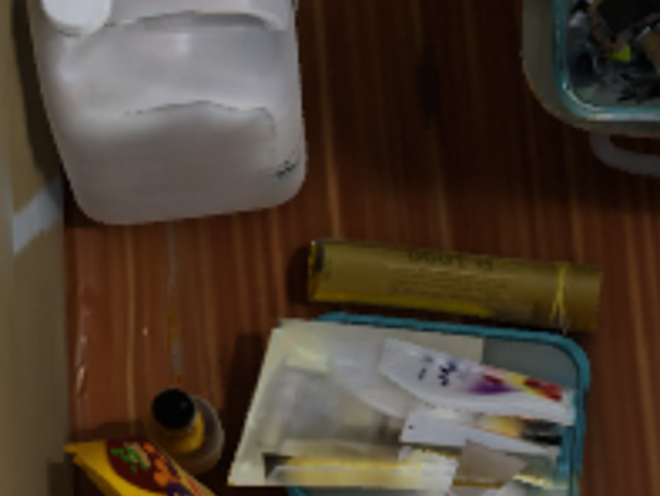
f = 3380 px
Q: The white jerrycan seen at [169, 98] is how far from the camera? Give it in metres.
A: 2.37
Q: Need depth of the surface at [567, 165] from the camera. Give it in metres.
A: 2.64
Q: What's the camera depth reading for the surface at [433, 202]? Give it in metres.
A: 2.63
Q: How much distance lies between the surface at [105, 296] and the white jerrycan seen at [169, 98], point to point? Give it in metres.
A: 0.29
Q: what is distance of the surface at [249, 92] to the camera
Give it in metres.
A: 2.38
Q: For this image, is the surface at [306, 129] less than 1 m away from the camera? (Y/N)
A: N
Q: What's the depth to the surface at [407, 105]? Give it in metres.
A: 2.65
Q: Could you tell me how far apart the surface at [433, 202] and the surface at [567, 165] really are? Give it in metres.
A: 0.11
